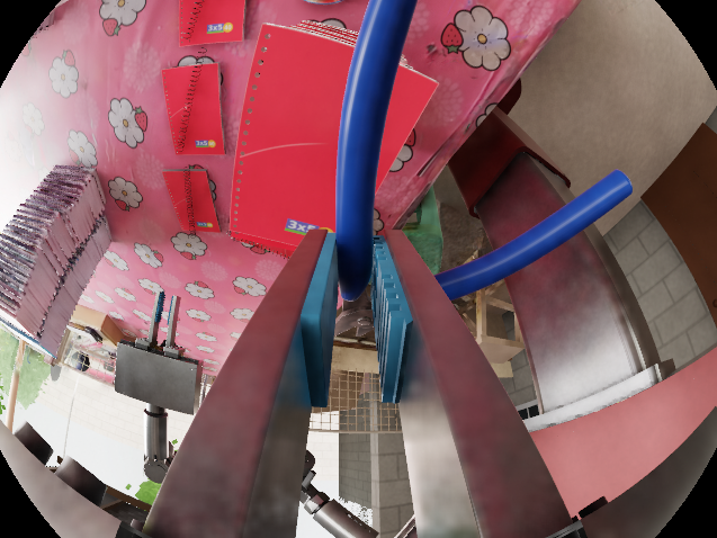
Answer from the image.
the point at (179, 234) distance to camera:
44.3 cm.
the blue handled cutters @ (353, 213) range from camera:
6.5 cm.
depth reading for the red notebook @ (207, 117):
27.4 cm.
